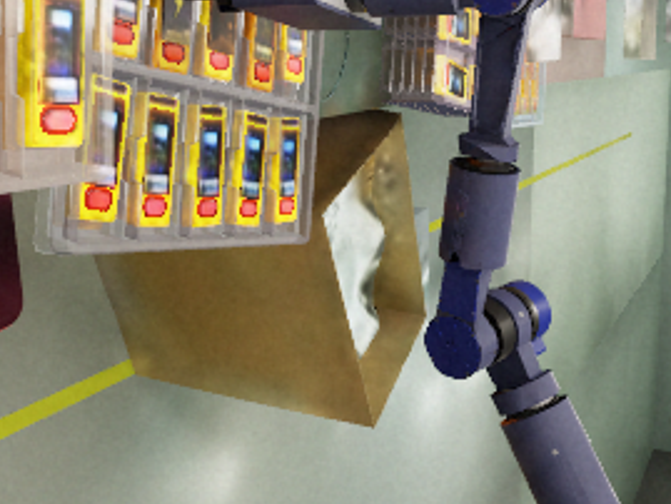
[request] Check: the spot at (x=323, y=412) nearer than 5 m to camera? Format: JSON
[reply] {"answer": true}
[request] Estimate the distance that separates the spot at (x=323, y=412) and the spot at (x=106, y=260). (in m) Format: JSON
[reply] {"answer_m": 0.59}
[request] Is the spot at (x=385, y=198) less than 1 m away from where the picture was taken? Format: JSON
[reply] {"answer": false}
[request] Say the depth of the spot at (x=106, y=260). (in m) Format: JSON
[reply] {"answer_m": 2.16}
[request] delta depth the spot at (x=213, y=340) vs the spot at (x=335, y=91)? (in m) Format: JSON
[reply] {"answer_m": 0.82}
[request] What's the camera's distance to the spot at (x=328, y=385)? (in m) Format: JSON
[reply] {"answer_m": 2.12}
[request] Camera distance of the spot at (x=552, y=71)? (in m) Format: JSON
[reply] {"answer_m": 2.58}
